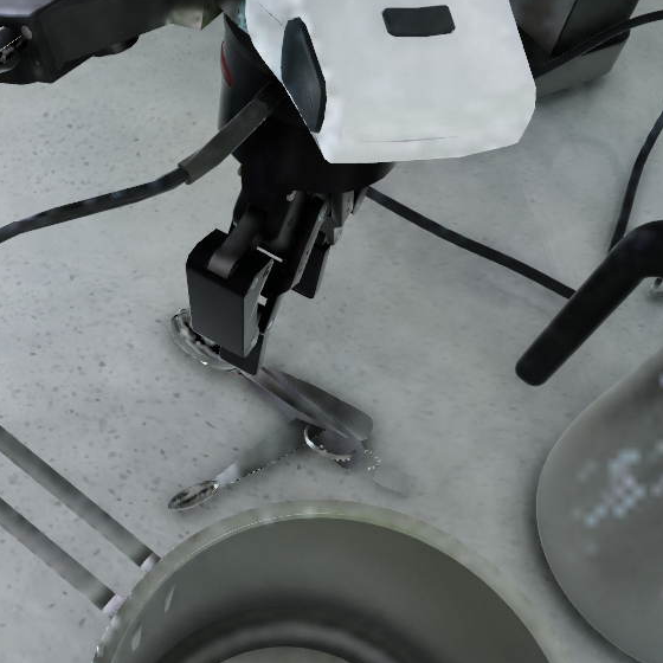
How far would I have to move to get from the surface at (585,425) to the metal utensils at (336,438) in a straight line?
12.3 cm
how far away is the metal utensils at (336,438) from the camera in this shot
46.0 cm
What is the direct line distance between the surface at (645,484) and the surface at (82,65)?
46.7 cm
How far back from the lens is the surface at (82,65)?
62.4 cm
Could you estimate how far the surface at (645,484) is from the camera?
37.7 cm
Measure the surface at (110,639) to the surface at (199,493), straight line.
15.7 cm
